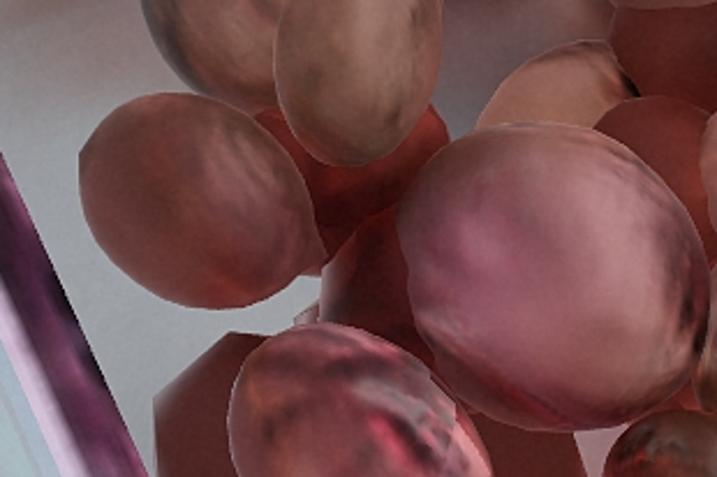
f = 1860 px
Question: I'm curious how wide the shallot seen at [505, 251] is. [centimetres] Roughly is fine.
Answer: approximately 4 cm

